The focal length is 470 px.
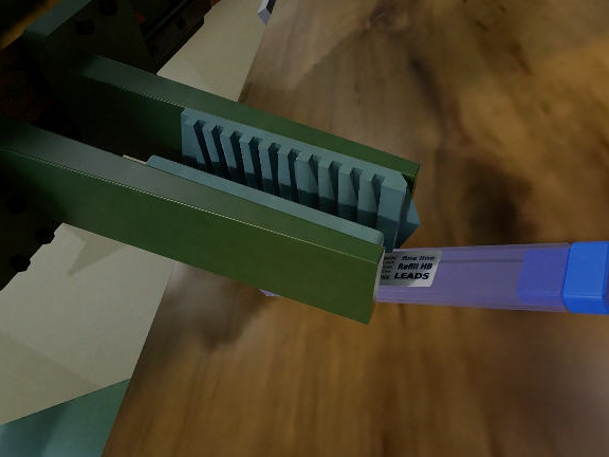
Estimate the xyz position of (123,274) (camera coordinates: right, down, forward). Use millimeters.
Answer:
(-561, 142, 1484)

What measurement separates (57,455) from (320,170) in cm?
62.4

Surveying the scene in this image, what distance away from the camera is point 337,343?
131 millimetres

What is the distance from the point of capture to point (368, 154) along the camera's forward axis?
0.276 feet

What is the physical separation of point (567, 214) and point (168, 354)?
0.467 feet

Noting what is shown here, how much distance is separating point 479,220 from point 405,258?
4.8 cm

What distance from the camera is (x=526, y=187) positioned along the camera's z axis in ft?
0.418

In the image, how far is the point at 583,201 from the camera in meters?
0.113

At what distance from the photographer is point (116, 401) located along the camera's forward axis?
22.20 inches

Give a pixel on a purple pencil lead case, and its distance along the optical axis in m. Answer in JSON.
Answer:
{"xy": [505, 287], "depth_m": 0.074}

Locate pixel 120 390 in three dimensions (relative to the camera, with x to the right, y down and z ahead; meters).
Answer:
(-0.221, 0.195, 0.575)

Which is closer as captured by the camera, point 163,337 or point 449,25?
point 163,337

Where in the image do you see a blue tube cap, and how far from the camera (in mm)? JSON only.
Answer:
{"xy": [586, 266], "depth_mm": 68}

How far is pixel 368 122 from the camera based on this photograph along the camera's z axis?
0.207 metres

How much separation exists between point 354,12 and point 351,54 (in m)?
0.071

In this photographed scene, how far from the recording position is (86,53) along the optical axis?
105mm

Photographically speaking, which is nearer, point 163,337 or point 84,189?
point 84,189

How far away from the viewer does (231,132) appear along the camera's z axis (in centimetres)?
8.9

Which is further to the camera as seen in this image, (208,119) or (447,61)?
(447,61)
